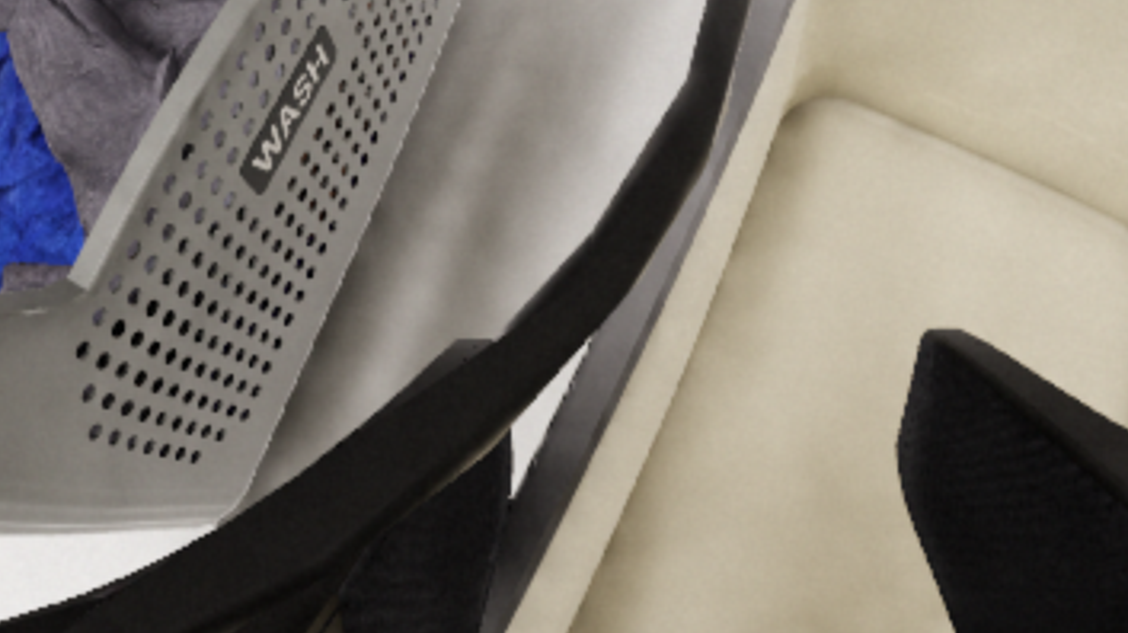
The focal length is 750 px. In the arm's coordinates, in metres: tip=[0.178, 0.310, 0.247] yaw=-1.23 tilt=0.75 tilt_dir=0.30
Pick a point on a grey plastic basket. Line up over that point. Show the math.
Grey plastic basket: at (7, 449)
Going straight down, the gripper lands at: (646, 465)
Offset right in the picture ≈ -0.167 m
Offset up in the picture ≈ -0.018 m, ignoring height (the point only appears above the landing spot because of the viewpoint)
Picture right, in the arm's axes = (cos(yaw), sin(yaw)) = (cos(-1.23), sin(-1.23)) = (0.334, -0.942)
Picture up, in the arm's axes = (-sin(yaw), cos(yaw)) = (0.942, 0.334)
Move = offset right × picture right + offset up × picture up = -0.167 × (0.334, -0.942) + (-0.018) × (0.942, 0.334) = (-0.073, 0.151) m
Target = tip + move = (0.178, 0.310) + (-0.073, 0.151) = (0.105, 0.461) m
Length of the move = √((-0.073)² + 0.151²) = 0.168 m
Lined up before the move (within 0.02 m)? 0.168 ≥ 0.02, so no
